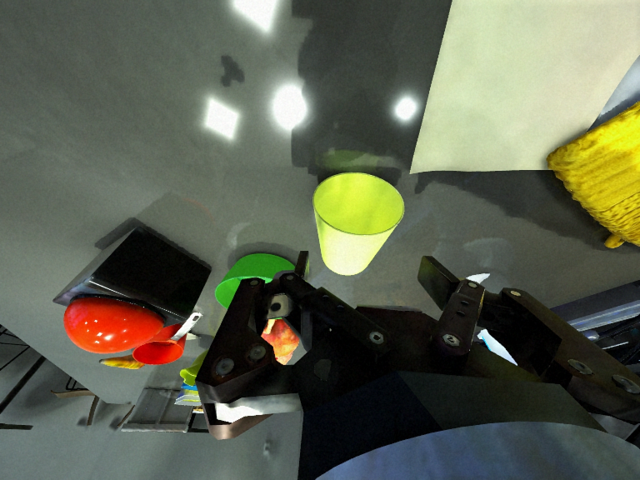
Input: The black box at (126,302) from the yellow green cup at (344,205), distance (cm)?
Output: Looks like 25.1 centimeters.
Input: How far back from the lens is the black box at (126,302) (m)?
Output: 0.216 meters, roughly.
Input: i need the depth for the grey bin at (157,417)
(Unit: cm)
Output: Roughly 102.4 centimeters from the viewpoint.
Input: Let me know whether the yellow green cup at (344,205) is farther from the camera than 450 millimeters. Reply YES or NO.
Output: NO
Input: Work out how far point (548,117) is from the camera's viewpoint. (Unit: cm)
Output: Looks like 15.7 centimeters.
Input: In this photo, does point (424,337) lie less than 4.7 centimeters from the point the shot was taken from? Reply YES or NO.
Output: NO
